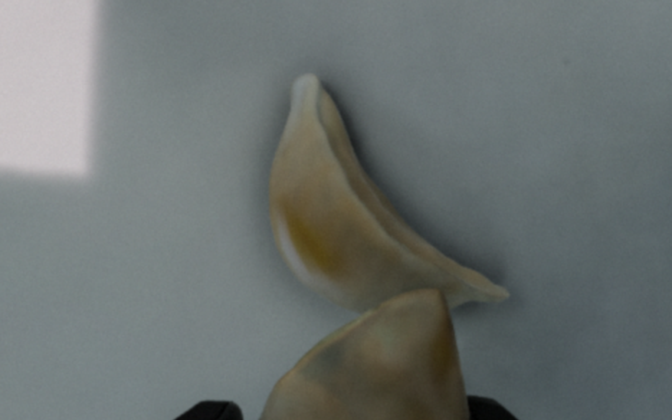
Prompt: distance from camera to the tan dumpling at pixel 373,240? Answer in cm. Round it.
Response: ~12 centimeters

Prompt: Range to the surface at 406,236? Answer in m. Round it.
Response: ~0.13 meters

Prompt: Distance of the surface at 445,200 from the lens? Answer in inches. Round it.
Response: ~6 inches

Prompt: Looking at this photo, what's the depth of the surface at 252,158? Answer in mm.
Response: ~145 millimeters

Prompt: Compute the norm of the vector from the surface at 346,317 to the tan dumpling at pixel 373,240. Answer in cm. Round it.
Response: ~4 centimeters

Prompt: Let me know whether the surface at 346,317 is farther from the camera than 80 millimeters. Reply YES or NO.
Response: YES

